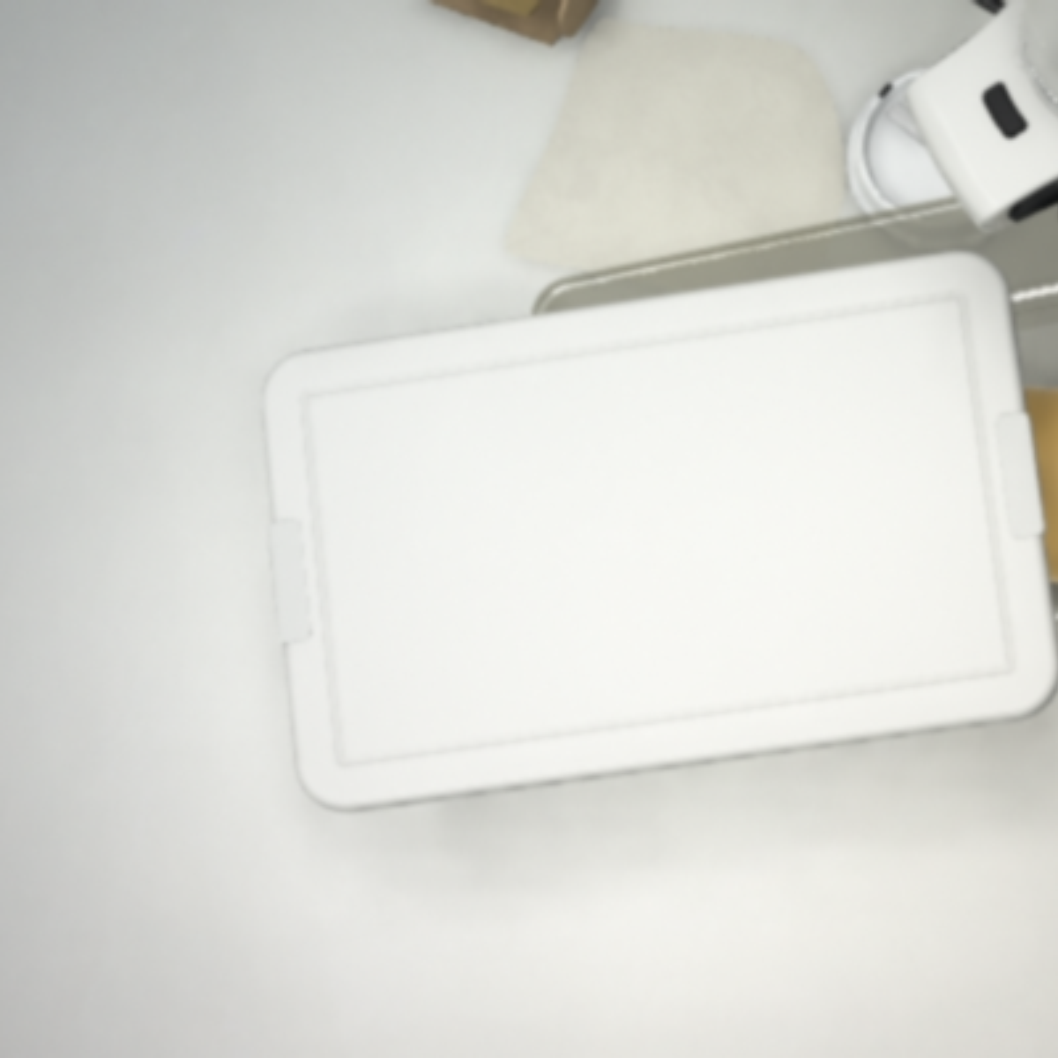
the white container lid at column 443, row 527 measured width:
0.2 meters
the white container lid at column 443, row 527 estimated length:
0.3 meters
